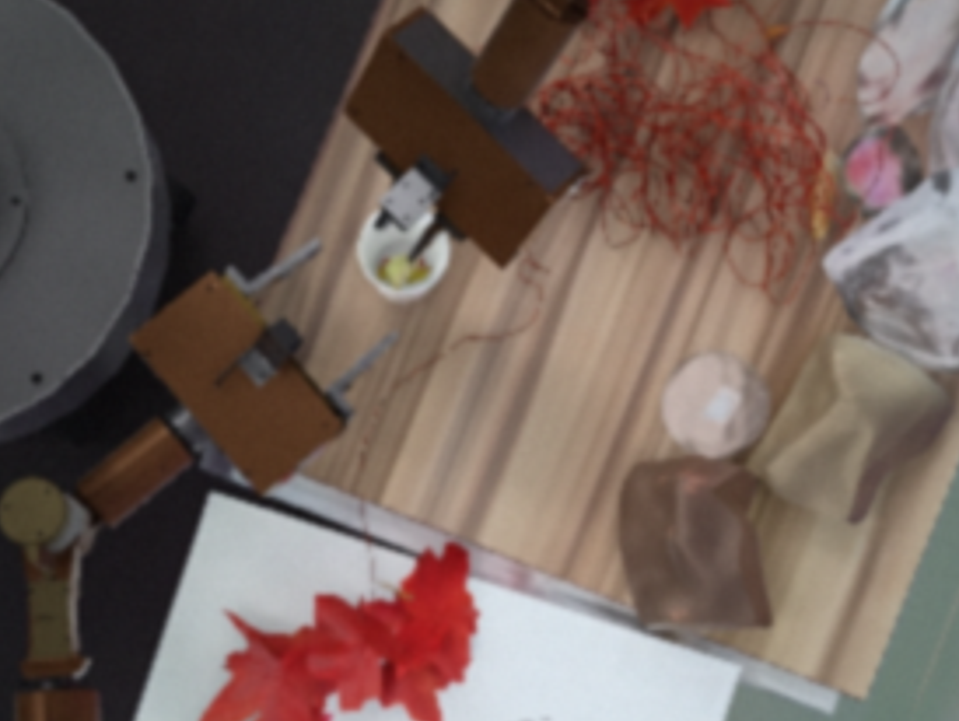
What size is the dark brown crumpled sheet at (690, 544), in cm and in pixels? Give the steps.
True size ≈ 14.2 cm
Edge pixels: (680, 459), (702, 633)
Size in the image = √((702 − 680)² + (633 − 459)²) = 175 px
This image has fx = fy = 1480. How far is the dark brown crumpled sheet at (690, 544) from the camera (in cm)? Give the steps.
Depth = focal length × true size / size in the image = 1480 × 14.2 / 175 = 120.1 cm
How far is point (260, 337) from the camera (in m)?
1.104
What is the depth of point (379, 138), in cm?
101.2
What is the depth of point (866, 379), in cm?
119.0
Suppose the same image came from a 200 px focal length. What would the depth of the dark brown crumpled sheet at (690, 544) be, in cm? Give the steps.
Depth = focal length × true size / size in the image = 200 × 14.2 / 175 = 16.2 cm
